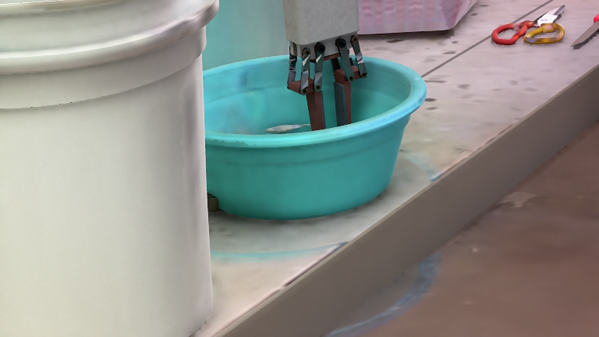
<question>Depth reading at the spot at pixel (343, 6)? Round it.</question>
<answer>around 1.8 meters</answer>
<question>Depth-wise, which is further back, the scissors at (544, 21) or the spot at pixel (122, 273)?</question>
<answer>the scissors at (544, 21)</answer>
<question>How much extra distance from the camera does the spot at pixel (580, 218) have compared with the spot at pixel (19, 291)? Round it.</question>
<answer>around 0.5 meters</answer>
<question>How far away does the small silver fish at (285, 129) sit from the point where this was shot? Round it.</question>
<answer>around 1.9 meters</answer>
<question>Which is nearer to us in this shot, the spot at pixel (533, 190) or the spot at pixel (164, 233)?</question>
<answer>the spot at pixel (164, 233)</answer>
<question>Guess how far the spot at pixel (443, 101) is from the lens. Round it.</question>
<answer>around 2.1 meters</answer>
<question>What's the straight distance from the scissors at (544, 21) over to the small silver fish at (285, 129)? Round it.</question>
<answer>around 0.6 meters</answer>
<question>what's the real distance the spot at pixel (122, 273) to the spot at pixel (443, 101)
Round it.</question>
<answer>around 0.8 meters</answer>
